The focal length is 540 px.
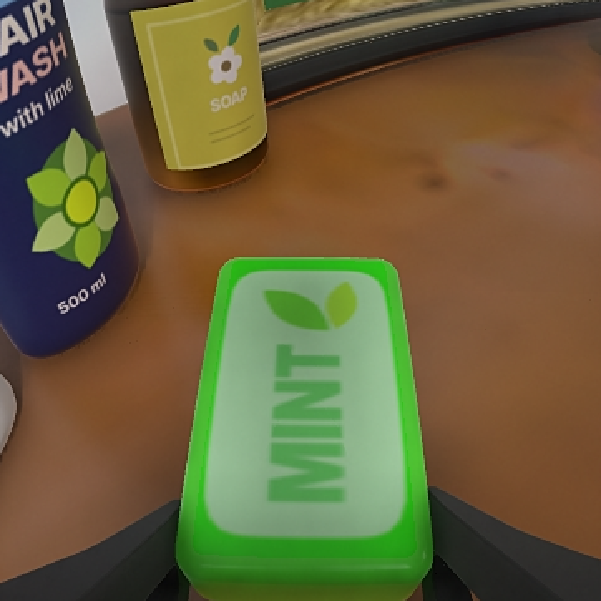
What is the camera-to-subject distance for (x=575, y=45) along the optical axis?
465 mm

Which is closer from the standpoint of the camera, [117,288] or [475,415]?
[475,415]

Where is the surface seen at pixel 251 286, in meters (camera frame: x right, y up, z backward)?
(-0.012, 0.004, -0.133)

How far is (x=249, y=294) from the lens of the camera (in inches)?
5.16

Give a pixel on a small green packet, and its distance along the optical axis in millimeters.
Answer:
[293, 432], 103 millimeters

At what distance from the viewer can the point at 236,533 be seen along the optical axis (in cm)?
8.8

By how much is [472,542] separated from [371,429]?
0.122ft

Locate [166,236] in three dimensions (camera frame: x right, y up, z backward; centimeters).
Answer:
(-6.8, 3.3, -26.8)

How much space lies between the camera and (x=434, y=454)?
178 mm

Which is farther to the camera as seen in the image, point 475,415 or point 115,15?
point 115,15

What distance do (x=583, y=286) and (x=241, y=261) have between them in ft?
0.572

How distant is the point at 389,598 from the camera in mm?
91

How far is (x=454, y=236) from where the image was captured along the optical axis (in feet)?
0.841

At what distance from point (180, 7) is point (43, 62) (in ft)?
0.288

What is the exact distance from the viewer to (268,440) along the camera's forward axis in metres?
0.102

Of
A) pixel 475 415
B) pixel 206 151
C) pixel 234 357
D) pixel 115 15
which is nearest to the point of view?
pixel 234 357

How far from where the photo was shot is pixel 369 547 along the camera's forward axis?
0.086 m

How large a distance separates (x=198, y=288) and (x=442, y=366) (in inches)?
4.44
